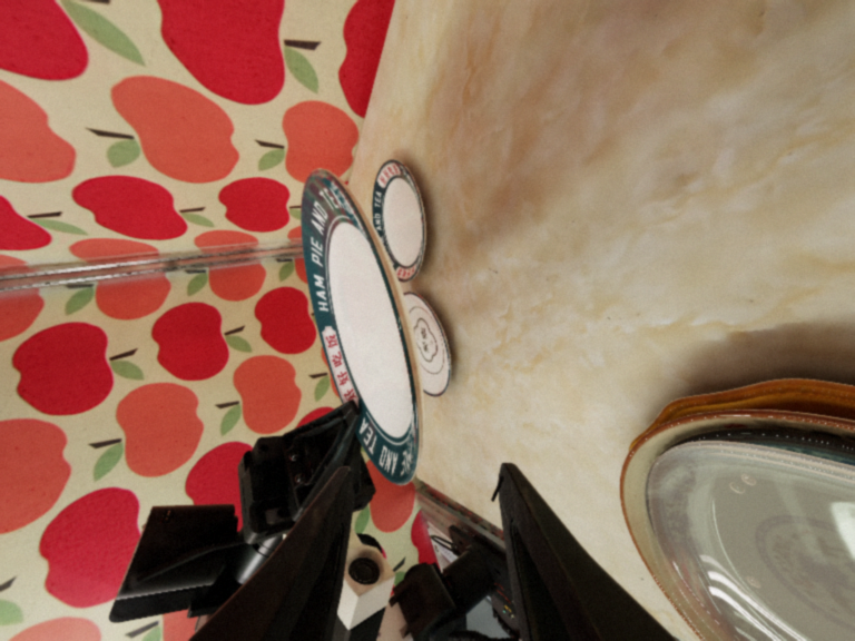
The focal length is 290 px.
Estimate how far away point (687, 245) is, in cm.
17.1
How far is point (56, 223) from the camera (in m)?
0.506
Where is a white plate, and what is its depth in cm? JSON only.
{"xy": [336, 247], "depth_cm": 18.8}
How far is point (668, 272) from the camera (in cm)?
18.2
